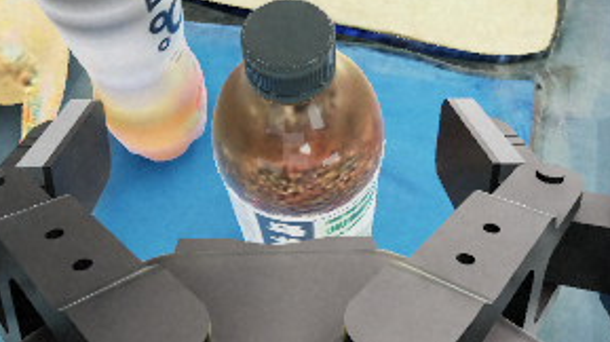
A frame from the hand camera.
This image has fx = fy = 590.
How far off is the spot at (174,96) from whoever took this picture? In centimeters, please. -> About 32.1 centimeters.
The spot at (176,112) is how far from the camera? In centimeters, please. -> About 32.9 centimeters.
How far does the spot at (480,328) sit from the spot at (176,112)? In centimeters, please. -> About 27.9 centimeters.
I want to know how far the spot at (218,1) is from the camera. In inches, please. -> About 17.0 inches.
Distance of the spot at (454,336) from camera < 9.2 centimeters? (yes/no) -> Yes.
